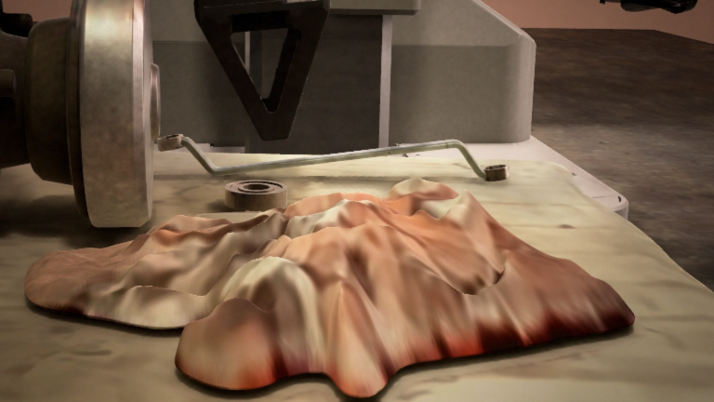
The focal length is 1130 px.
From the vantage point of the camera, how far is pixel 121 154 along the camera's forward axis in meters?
0.52

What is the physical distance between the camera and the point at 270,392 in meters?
0.39

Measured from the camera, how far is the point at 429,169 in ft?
2.42

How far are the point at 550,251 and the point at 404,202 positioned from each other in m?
0.10

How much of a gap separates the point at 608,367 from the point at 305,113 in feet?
1.93

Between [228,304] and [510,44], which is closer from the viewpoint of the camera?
[228,304]

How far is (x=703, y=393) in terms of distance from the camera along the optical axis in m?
0.39

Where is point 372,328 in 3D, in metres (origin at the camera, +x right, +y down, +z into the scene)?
(0.005, 0.045, 0.398)

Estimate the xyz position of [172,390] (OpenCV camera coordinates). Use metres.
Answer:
(-0.063, 0.064, 0.384)

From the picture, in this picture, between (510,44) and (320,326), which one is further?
(510,44)

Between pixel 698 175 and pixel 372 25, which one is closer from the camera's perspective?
pixel 372 25

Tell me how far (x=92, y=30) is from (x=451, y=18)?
65.9 centimetres

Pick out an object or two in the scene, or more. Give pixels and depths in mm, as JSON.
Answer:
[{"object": "orange rag", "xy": [305, 274], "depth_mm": 418}, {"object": "long silver wrench", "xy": [489, 175], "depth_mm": 701}]

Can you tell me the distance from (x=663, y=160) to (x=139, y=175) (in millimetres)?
2009

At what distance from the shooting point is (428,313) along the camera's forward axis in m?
0.42

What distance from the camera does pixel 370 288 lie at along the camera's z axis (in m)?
0.42

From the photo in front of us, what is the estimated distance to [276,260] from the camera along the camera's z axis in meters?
0.43

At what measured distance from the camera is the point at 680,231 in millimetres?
1831
